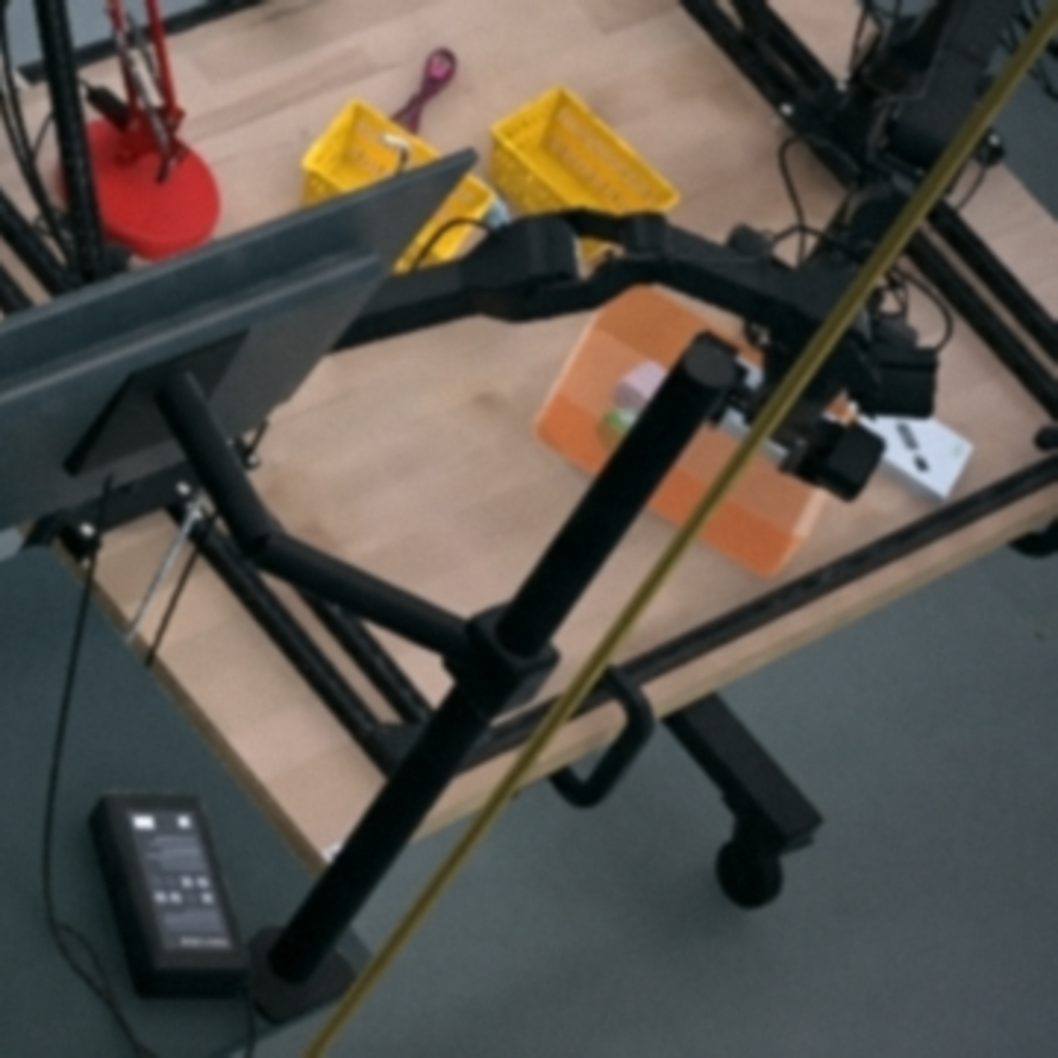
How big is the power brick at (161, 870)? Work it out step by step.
True size ≈ 16.6 cm
Edges: (139, 794), (198, 999)
Apparent size = √((198 − 139)² + (999 − 794)²) = 213 px
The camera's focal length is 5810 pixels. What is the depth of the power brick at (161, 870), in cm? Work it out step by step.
Depth = focal length × true size / apparent size = 5810 × 16.6 / 213 = 452.8 cm
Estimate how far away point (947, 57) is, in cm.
493.6
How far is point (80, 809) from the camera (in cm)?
434.3
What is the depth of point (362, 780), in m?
4.670
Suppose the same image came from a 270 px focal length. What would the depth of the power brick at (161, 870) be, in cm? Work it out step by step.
Depth = focal length × true size / apparent size = 270 × 16.6 / 213 = 21.0 cm
